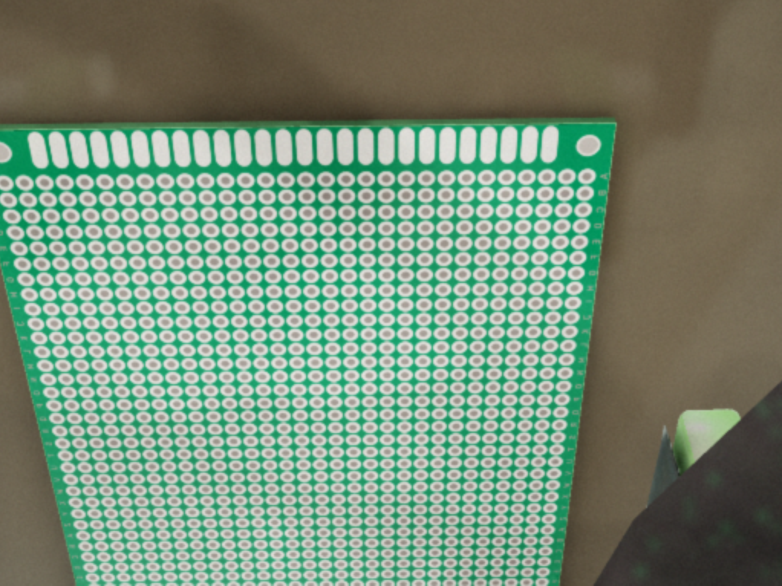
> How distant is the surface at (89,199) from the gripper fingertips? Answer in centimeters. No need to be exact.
~4 cm
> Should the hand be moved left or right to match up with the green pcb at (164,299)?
left
